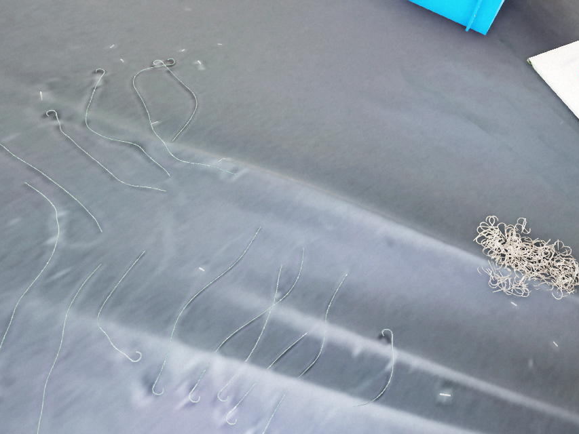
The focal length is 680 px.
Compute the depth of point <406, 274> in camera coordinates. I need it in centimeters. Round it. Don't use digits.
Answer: fifty-one centimetres
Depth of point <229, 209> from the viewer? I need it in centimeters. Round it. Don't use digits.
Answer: fifty-two centimetres
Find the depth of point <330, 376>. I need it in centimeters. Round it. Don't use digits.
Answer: forty-six centimetres
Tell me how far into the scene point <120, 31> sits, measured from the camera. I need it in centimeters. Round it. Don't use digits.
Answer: sixty-one centimetres
